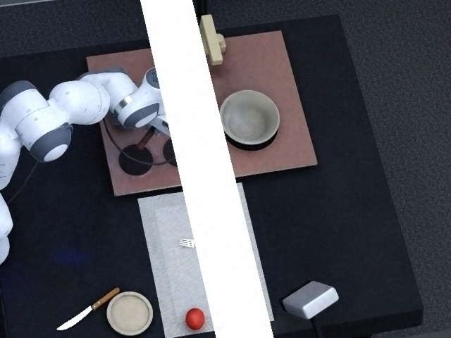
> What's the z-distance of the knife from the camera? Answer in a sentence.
I'd say 13.2 feet.
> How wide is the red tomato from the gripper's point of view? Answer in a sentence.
It measures about 0.2 feet.
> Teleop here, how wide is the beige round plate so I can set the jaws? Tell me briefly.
Close to 0.4 feet.
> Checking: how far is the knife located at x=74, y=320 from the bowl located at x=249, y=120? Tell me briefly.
Roughly 2.7 feet in a straight line.
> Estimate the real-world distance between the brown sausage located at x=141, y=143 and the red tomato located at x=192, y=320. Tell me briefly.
1.7 feet
